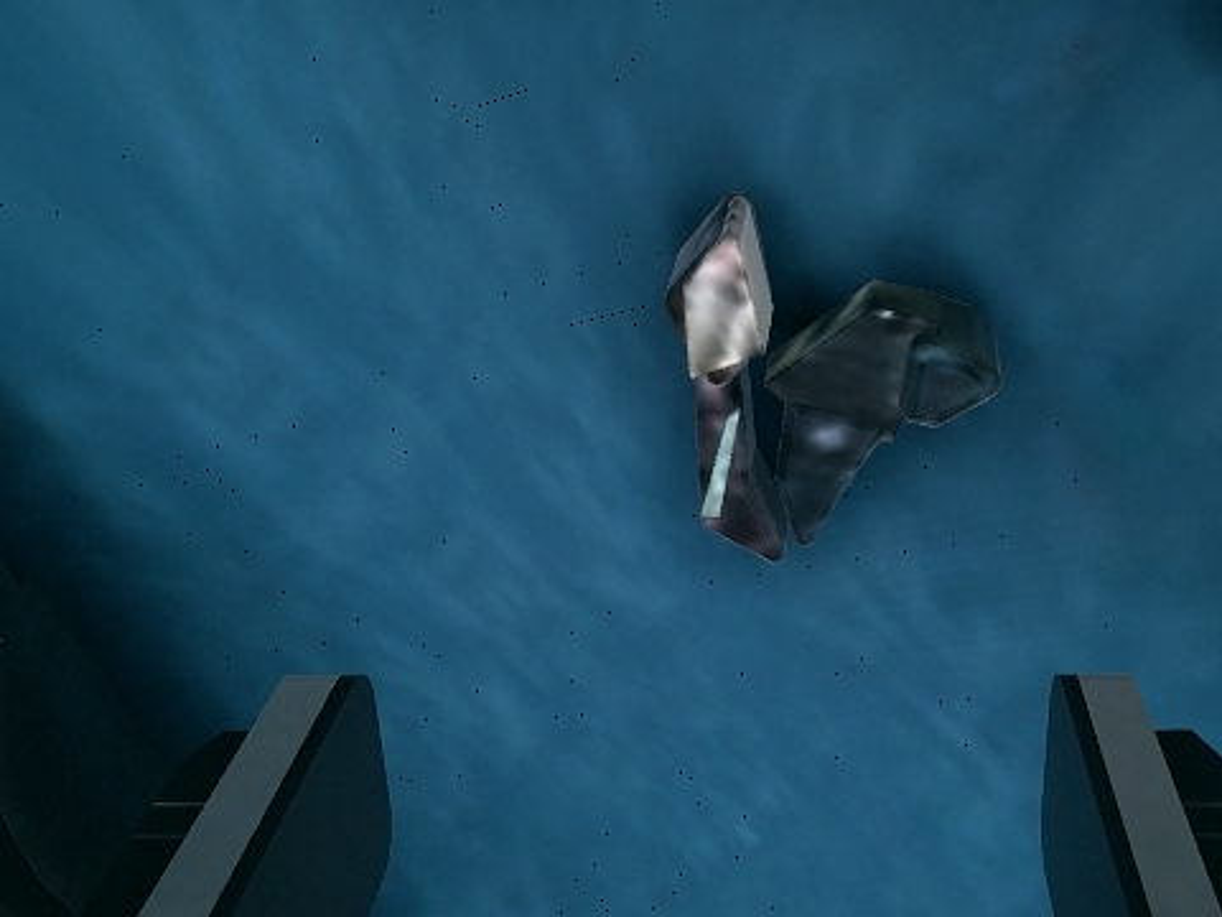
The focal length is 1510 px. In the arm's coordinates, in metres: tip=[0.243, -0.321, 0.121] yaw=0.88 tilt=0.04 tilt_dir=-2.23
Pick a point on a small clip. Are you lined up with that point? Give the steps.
Small clip: at (826, 365)
Where the gripper would land: (778, 365)
Error right in the image ≈ 0.008 m
Error up in the image ≈ 0.006 m
Image right, in the arm's axes = (cos(yaw), sin(yaw)) = (cos(0.88), sin(0.88)) = (0.637, 0.771)
Image up, in the arm's axes = (-sin(yaw), cos(yaw)) = (-0.771, 0.637)
Move = error right × image right + error up × image up = 0.008 × (0.637, 0.771) + 0.006 × (-0.771, 0.637) = (0.000, 0.010) m
Target = tip + move = (0.243, -0.321) + (0.000, 0.010) = (0.243, -0.311) m
Distance to move = √(0.000² + 0.010²) = 0.010 m
Lined up (within 0.02 m)? 0.010 < 0.02, so yes
